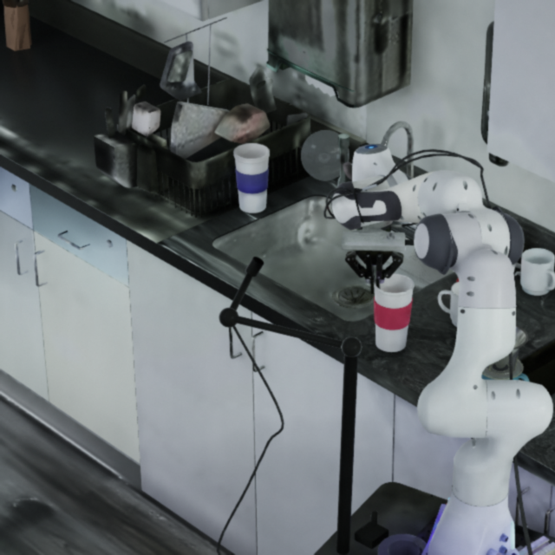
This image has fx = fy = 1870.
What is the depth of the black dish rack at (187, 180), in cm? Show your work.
Real size: about 43.6 cm
Edge pixels: (140, 188), (268, 78)
Size in pixels = sqrt((268 - 140)^2 + (188 - 78)^2) = 169 px
Depth = focal length * real size / size in pixels = 1870 * 43.6 / 169 = 482.4 cm
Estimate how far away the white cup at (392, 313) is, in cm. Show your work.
Real size: about 8.2 cm
Edge pixels: (373, 313), (410, 313)
Size in pixels = 410 - 373 = 37 px
Depth = focal length * real size / size in pixels = 1870 * 8.2 / 37 = 414.4 cm
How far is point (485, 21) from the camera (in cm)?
443.4
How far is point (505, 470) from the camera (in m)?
3.59
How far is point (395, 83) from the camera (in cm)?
464.8
